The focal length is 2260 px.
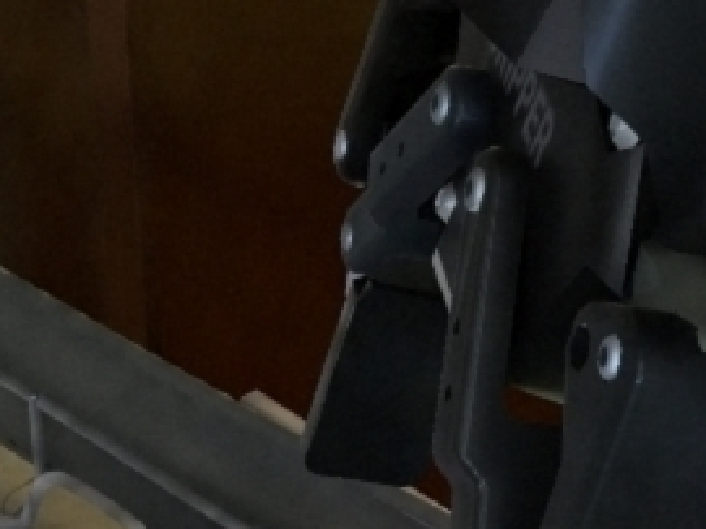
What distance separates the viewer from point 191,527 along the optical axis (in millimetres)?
620

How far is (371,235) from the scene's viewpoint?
36.3 cm

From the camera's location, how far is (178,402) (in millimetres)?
600

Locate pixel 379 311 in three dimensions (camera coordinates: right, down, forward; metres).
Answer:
(0.004, 0.008, 0.376)

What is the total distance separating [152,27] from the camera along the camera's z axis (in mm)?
1510

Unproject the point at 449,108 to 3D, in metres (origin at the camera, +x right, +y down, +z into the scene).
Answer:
(0.014, -0.022, 0.320)

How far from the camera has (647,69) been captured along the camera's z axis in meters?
0.27

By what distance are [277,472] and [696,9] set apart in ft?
1.09

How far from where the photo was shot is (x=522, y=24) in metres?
0.27

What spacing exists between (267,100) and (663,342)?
3.908ft

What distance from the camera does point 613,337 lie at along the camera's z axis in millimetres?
257

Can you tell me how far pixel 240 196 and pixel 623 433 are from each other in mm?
1265

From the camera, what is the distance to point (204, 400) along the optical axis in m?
0.58

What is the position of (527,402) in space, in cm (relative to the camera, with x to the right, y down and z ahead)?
(10.4, 8.2, 134.6)

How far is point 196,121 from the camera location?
1.51m
